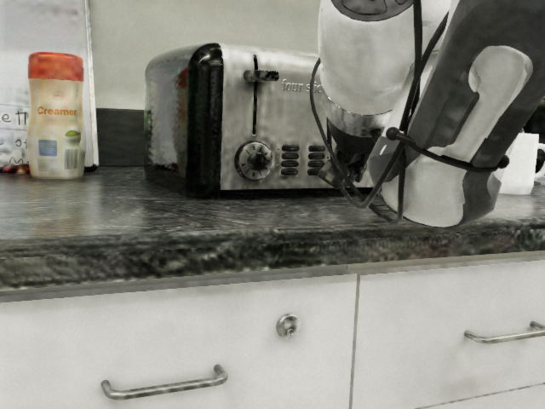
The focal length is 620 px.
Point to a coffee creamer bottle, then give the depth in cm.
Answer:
[60, 118], 85.7 cm

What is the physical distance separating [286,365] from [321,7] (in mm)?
337

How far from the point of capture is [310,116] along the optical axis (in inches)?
30.74

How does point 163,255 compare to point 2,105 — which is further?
point 2,105

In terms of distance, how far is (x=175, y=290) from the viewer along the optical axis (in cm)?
55.0

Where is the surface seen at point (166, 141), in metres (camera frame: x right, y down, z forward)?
(-0.137, -0.081, 0.807)

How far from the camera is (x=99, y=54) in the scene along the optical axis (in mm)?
1075

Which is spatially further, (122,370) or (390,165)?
(122,370)

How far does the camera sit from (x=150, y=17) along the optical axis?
1103mm

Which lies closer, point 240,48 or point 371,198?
point 371,198

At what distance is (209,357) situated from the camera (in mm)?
573

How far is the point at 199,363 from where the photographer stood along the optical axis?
57.0cm

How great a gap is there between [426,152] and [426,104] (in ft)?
0.137

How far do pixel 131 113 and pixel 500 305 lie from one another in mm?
691

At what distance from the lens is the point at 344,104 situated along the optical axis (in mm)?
551

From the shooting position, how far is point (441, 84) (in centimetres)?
35.0

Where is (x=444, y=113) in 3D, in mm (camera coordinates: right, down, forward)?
(101, -53, 367)

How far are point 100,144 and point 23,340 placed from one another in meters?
0.624
